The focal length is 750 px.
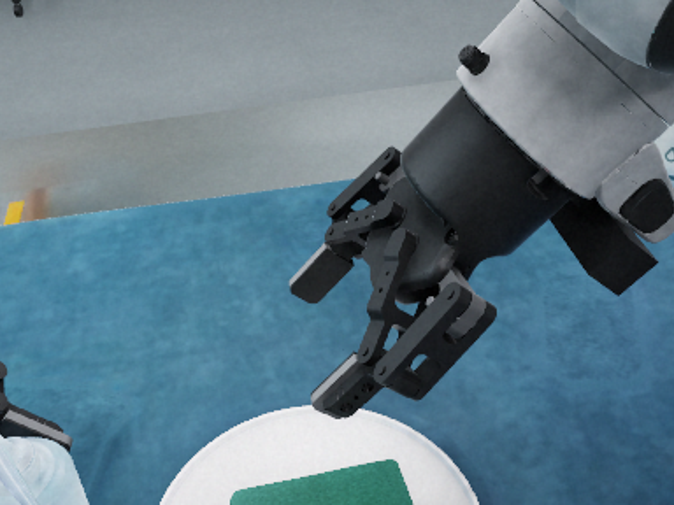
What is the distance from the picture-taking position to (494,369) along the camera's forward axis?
0.572m

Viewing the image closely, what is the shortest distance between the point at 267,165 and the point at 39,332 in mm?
1638

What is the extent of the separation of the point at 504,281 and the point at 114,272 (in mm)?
348

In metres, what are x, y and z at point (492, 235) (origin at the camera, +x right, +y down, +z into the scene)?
(0.071, -0.008, 0.348)

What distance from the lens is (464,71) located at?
0.345 metres

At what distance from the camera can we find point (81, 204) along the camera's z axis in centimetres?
209.3

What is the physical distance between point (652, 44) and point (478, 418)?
0.350 meters

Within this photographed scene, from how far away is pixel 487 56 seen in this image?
33.3 centimetres

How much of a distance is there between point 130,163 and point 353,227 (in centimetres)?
197.0

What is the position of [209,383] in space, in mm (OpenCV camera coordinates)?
(-97, 99, 569)

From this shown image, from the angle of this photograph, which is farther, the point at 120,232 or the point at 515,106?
the point at 120,232

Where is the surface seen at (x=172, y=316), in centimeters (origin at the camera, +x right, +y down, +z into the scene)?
(-13.8, 5.4, 63.0)

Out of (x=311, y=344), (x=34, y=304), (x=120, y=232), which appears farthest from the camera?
(x=120, y=232)

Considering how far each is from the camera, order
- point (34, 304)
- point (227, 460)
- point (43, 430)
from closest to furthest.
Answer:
point (43, 430), point (227, 460), point (34, 304)

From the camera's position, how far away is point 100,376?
1.897 feet

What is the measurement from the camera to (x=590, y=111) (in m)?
0.312

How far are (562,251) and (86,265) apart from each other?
0.434m

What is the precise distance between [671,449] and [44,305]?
1.652ft

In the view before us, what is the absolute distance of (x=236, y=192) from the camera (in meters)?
2.116

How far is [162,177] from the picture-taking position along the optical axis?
2190mm

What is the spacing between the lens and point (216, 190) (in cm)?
212.7

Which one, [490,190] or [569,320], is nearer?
[490,190]

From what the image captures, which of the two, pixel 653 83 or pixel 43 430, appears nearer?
pixel 653 83
